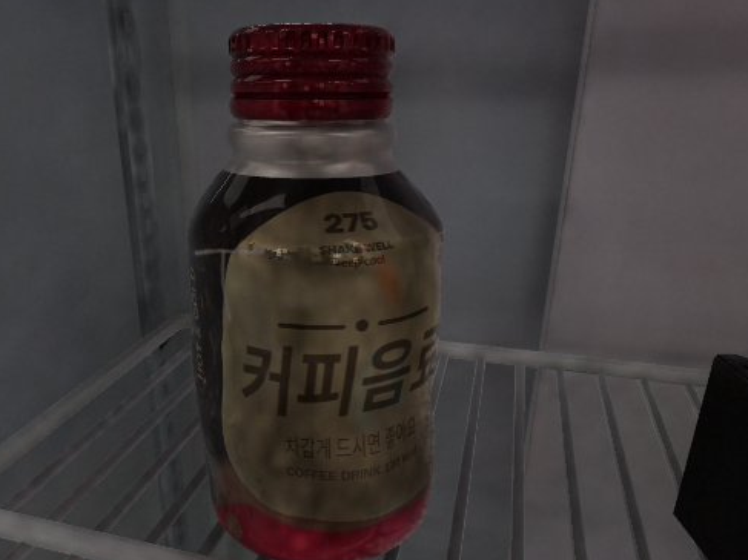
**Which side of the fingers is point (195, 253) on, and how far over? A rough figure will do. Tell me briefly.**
1 inch left, approximately.

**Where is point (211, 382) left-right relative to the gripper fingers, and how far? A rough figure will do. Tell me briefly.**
Estimate: 1 inch left.

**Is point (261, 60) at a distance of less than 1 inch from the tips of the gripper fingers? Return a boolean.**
False

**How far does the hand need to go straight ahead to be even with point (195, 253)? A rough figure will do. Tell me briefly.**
Approx. 2 inches.

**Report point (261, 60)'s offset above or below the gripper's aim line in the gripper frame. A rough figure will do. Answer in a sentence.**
Go 2 inches up.

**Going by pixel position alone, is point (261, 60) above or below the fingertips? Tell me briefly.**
In the photo, point (261, 60) is above the fingertips.

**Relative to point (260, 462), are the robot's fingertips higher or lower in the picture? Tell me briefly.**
In the picture, the robot's fingertips appear higher than point (260, 462).

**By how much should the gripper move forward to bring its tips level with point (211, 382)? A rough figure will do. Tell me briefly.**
Still 2 inches.

